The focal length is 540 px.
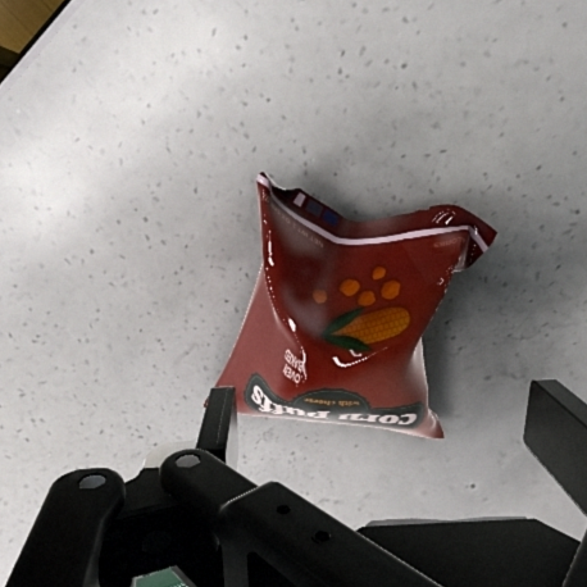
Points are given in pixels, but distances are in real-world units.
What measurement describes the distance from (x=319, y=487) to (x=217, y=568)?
0.24 meters

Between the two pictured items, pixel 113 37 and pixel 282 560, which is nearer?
pixel 282 560

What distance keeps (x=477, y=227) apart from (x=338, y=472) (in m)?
0.17

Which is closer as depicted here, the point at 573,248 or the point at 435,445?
the point at 573,248

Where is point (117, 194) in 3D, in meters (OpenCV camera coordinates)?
(-0.092, -0.052, 0.288)

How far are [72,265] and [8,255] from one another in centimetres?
3.4

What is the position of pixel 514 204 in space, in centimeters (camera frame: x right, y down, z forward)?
(11.8, -4.7, 29.8)

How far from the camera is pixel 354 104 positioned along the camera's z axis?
0.928ft

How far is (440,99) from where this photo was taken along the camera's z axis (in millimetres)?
284

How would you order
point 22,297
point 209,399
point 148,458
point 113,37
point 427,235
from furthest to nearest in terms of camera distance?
point 22,297
point 113,37
point 427,235
point 209,399
point 148,458

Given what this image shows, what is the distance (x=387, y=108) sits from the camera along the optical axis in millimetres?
284

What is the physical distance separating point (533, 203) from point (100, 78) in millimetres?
232

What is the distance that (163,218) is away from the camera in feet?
0.96

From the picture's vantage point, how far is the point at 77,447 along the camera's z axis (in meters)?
0.32

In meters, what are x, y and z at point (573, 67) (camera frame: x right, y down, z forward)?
(0.139, -0.112, 0.283)

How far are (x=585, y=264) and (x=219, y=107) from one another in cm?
21.5

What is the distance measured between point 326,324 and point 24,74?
19.2cm

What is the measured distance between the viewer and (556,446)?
14.2 cm

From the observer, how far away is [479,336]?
316 mm

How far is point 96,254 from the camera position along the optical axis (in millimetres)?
295

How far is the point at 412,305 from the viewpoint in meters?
0.24

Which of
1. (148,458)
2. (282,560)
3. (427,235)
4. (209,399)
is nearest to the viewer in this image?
(282,560)

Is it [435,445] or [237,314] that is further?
[435,445]
